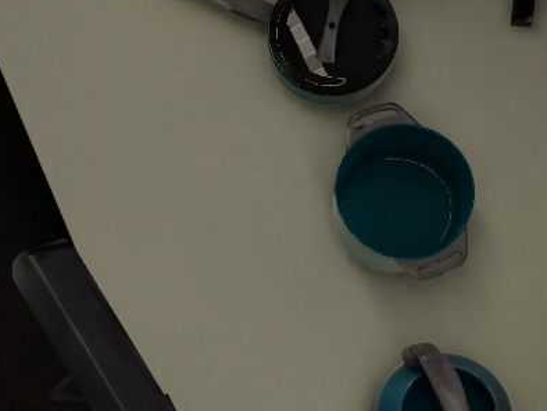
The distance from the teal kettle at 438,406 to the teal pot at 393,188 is 0.19 m.
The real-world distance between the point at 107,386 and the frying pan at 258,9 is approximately 0.56 m.
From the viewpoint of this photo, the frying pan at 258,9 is 1.50 m away.
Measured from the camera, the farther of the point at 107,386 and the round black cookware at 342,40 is the round black cookware at 342,40.
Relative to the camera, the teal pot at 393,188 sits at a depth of 1.49 m.
